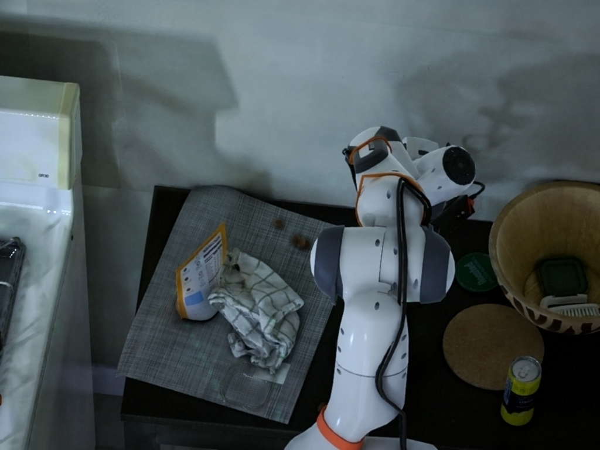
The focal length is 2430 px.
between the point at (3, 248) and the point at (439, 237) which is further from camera the point at (3, 248)
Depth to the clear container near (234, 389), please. 4.29 metres
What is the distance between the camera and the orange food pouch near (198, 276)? 4.28 metres
